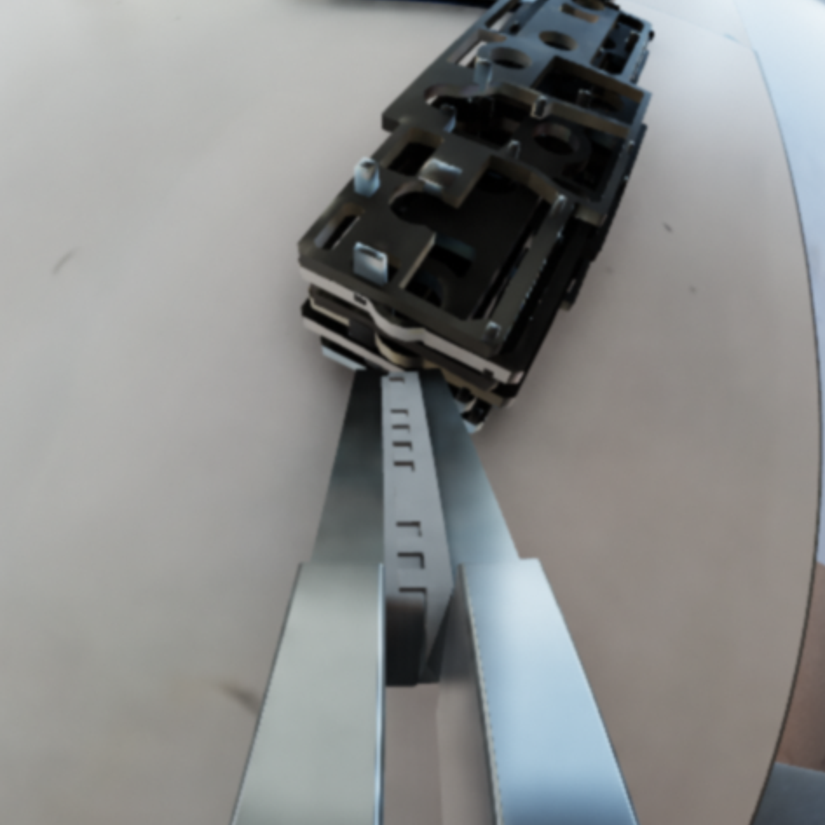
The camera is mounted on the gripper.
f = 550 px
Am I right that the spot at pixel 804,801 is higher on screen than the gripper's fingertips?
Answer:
No.
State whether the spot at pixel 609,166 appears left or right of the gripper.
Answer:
Confirmed: right.
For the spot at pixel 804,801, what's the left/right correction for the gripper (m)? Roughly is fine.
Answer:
I'd say 0.30 metres right.
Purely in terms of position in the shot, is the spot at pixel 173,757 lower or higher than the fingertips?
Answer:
In the shot, the spot at pixel 173,757 appears lower than the fingertips.
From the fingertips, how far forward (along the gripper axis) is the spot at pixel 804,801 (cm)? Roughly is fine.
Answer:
Something like 2 centimetres.
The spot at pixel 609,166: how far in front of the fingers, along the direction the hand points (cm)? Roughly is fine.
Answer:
Roughly 3 centimetres ahead of the tips.
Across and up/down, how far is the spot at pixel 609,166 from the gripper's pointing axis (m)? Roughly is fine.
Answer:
Move 0.04 metres right and 0.04 metres up.
